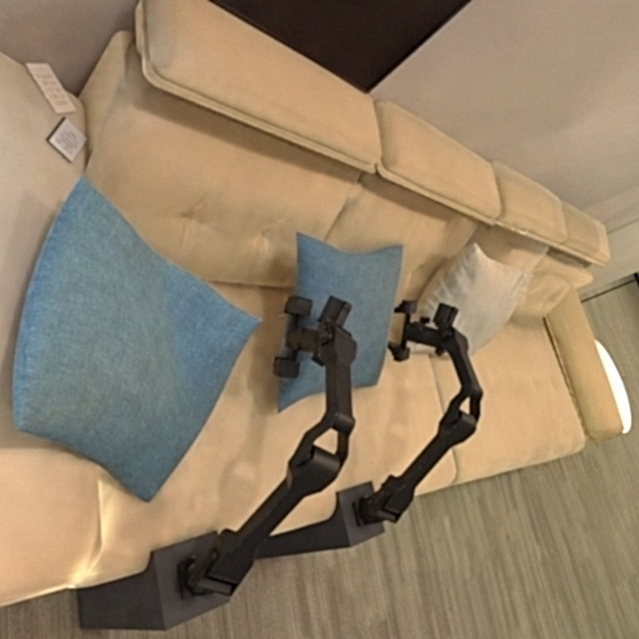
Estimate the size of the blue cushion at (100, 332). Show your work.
Actual span: about 35.7 cm
Opposite edges: (28, 291), (218, 398)
Span in pixels = sqrt((218 - 28)^2 + (398 - 291)^2) = 218 px
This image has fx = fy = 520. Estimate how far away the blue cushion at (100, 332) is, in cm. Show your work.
Depth = focal length * actual span / span in pixels = 520 * 35.7 / 218 = 85.2 cm
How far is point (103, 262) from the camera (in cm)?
83.5
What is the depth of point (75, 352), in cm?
74.9
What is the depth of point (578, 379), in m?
2.663
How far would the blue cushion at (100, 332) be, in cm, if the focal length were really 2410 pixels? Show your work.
Depth = focal length * actual span / span in pixels = 2410 * 35.7 / 218 = 394.7 cm
